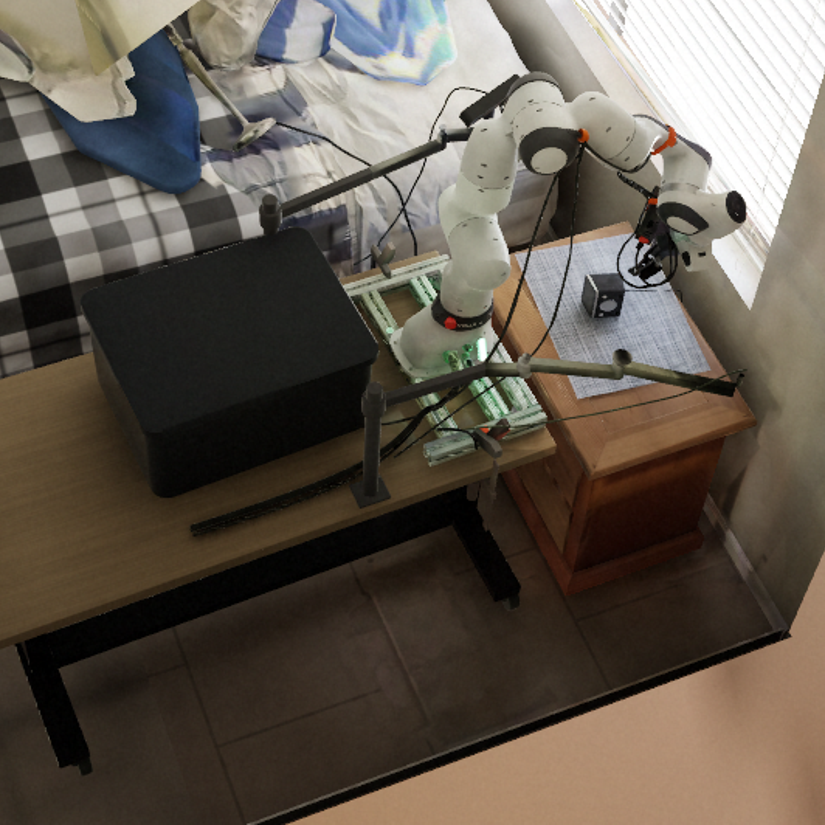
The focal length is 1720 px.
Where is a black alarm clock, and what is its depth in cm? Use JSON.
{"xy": [599, 301], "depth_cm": 397.4}
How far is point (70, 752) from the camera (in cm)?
375.8
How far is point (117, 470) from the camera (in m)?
3.507
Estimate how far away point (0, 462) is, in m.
3.487
